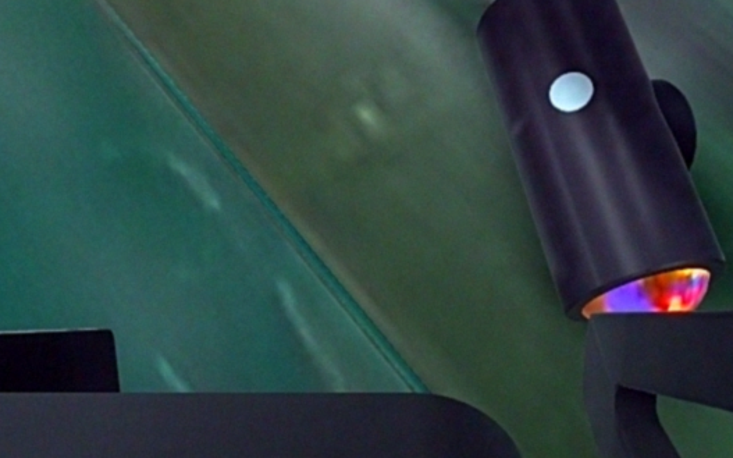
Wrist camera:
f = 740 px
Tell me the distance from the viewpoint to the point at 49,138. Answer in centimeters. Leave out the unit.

26.3

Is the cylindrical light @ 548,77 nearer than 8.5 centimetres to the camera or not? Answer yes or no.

No.

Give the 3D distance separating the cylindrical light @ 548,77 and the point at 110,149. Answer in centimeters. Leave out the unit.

15.0

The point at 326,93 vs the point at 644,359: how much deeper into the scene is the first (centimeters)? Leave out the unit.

17.1

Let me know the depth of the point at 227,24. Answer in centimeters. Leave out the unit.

27.7

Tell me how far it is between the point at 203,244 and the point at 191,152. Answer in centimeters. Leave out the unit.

3.5

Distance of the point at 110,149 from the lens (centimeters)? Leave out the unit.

25.9

